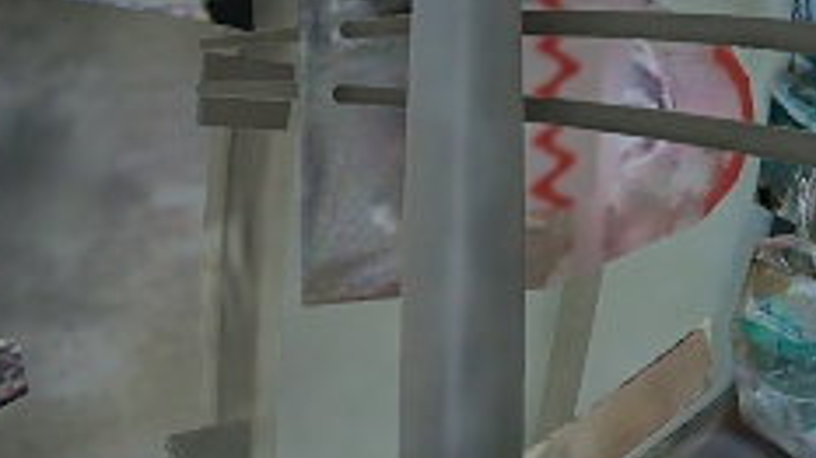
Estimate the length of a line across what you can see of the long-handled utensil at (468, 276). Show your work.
Real size ≈ 1.8 cm
Edges: (403, 275), (524, 277)
Apparent size = √((524 − 403)² + (277 − 275)²) = 121 px
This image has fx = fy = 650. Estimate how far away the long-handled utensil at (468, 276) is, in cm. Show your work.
Depth = focal length × real size / apparent size = 650 × 1.8 / 121 = 9.7 cm
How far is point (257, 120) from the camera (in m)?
0.210
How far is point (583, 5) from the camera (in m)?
0.189
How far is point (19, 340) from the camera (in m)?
0.104
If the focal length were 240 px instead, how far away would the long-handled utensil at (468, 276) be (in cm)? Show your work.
Depth = focal length × real size / apparent size = 240 × 1.8 / 121 = 3.6 cm
